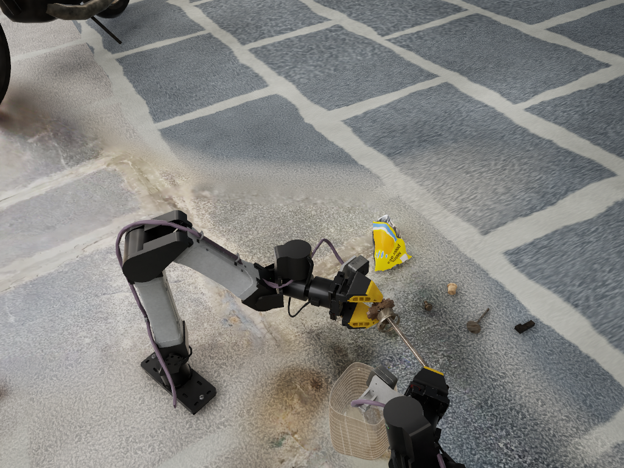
> For this image, determine the depth of the torn yellow packet located at column 394, row 249. I need it in inches.
About 56.0 inches.
> please estimate depth for the long metal rod located at column 411, row 348
I need it in inches.
About 39.1 inches.
> What is the depth separation between the spot at pixel column 378, row 393 and the spot at pixel column 269, row 301, the farther of the two? I need it in inches.
About 7.0 inches.
> In the actual world, the torn yellow packet located at column 394, row 249 is how far from the long metal rod located at column 411, row 348? I need it in inches.
About 18.1 inches.
